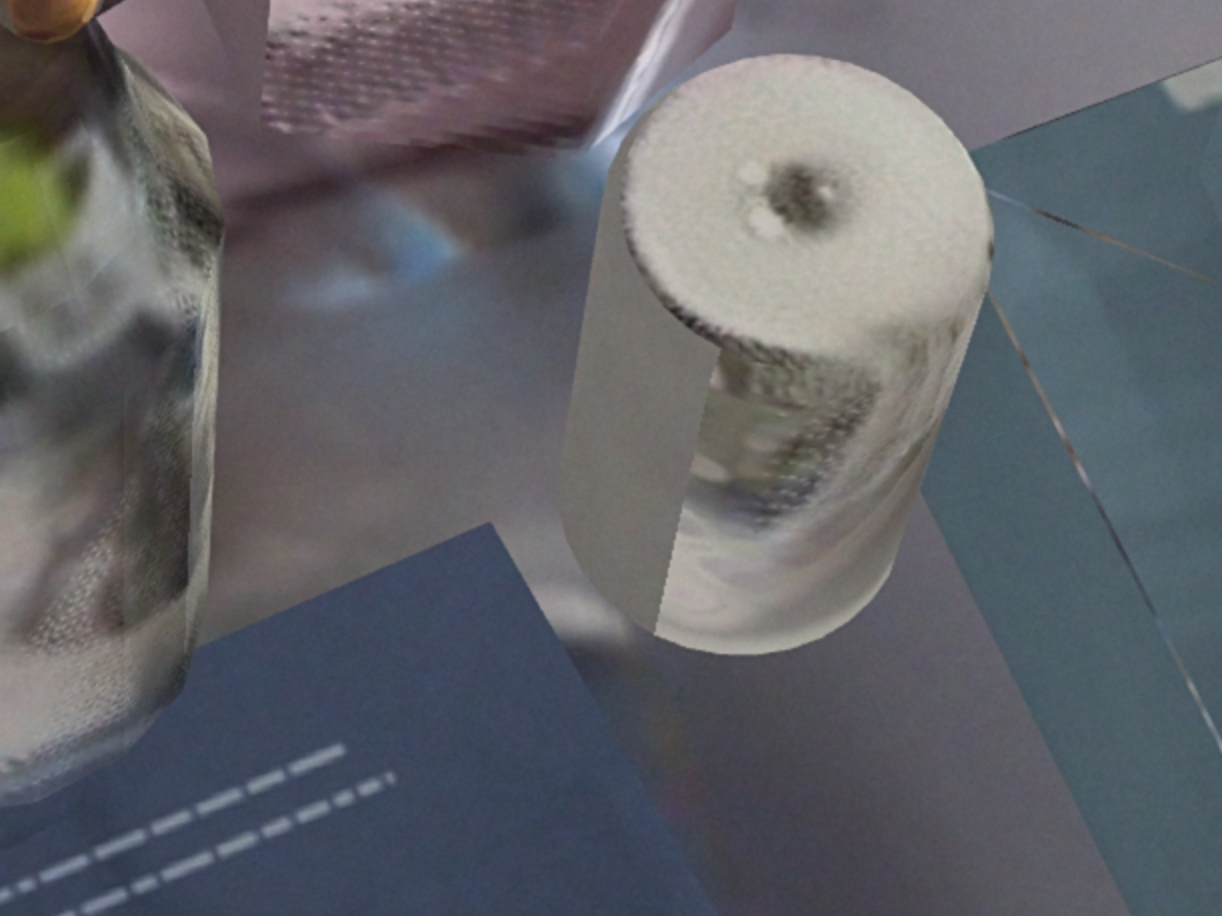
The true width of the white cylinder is 5cm.
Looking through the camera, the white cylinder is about 76cm away.
